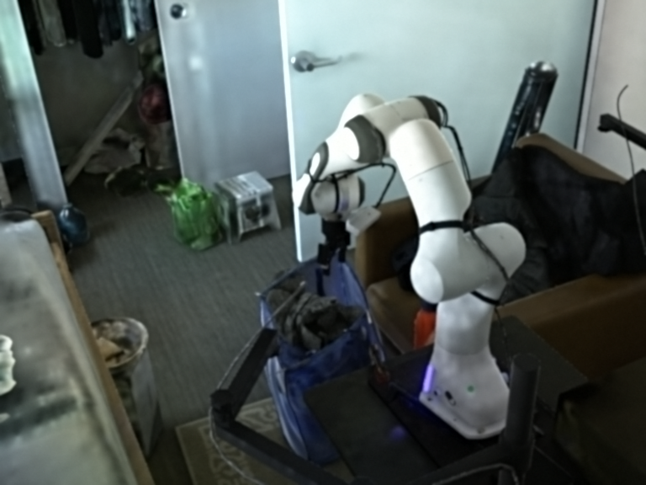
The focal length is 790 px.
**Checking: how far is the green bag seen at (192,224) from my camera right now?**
359 centimetres

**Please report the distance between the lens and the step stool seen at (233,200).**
360 centimetres

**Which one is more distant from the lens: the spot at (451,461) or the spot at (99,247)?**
The spot at (99,247)

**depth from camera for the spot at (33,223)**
183 centimetres

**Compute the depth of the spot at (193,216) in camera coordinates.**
356 centimetres

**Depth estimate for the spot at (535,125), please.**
288 centimetres

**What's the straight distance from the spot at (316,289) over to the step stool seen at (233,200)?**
122 centimetres

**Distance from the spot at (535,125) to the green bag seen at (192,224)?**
158 centimetres

